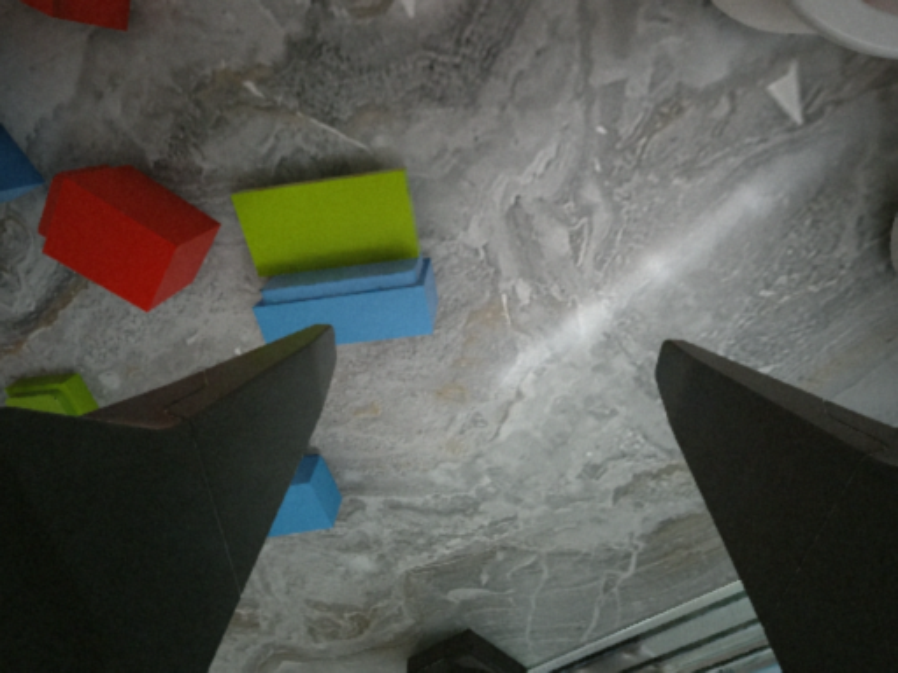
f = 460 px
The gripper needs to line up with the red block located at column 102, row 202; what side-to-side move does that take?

It comes to 12.8 centimetres to the left.

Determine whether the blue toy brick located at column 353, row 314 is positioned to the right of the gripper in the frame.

No.

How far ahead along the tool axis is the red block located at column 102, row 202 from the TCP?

5.1 centimetres along the approach axis.

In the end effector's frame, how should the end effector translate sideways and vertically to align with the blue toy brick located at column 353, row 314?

To line the gripper up with the blue toy brick located at column 353, row 314 in its own frame, it should move 4.8 centimetres to the left and 1.5 centimetres down.

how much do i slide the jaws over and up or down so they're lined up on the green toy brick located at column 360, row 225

4.7 centimetres to the left and 1.4 centimetres up, then it's aligned.

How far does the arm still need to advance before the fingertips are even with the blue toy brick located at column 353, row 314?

Around 5.1 centimetres forward.

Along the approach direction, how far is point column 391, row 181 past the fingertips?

Approx. 6.8 centimetres.

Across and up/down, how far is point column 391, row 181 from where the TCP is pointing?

The move is 3.5 centimetres to the left and 2.9 centimetres up.

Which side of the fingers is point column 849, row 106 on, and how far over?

Probably 12.1 centimetres to the right.

